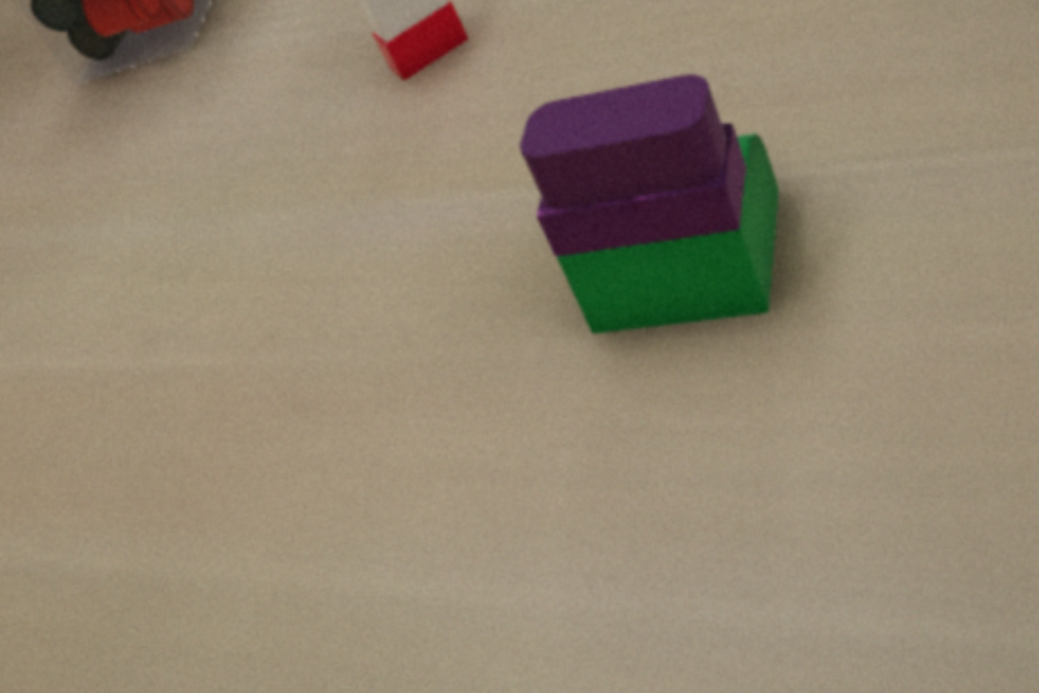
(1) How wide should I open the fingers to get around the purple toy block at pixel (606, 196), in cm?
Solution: 6.5 centimetres.
